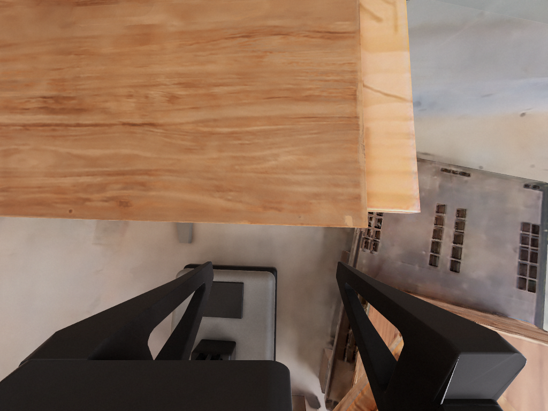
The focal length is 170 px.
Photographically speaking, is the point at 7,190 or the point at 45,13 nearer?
the point at 7,190

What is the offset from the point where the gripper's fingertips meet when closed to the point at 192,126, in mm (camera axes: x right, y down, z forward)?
(-93, -135, 71)

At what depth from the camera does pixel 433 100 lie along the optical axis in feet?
3.385

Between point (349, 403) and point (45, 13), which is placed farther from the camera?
point (349, 403)

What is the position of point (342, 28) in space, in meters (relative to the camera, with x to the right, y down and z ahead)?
(0.080, -0.206, 0.202)

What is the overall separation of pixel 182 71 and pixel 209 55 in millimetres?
38

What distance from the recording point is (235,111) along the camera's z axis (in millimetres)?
196

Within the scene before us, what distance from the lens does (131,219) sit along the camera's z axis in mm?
187

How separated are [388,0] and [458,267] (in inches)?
41.15

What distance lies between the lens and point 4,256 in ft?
3.511

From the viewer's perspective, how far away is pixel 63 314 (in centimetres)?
100.1

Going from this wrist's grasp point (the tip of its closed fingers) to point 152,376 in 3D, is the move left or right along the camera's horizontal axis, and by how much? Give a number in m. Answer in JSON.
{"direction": "left", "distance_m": 0.030}

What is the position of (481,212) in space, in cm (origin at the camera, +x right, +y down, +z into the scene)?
(96.0, 3.3, 80.6)

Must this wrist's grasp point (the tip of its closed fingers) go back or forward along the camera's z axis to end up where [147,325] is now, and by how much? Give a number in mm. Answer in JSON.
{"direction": "back", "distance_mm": 62}

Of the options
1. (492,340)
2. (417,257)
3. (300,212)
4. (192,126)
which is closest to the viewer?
(492,340)

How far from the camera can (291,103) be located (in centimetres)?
19.3

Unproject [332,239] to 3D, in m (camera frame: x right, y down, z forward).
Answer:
(0.321, 0.188, 0.964)

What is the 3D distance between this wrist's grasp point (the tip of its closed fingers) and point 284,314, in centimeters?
96.7

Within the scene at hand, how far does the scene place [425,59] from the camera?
3.508 ft

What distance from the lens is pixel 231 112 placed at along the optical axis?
19.7 cm

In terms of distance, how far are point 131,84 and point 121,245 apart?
1.167 metres

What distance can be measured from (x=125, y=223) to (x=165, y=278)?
0.415 meters

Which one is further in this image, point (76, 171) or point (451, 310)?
point (451, 310)

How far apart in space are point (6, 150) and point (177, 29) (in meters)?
0.253

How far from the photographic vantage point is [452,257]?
32.13 inches

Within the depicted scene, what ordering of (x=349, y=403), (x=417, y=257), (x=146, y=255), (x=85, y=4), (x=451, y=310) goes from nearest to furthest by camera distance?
(x=85, y=4) < (x=349, y=403) < (x=451, y=310) < (x=417, y=257) < (x=146, y=255)

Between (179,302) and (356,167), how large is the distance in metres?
0.184
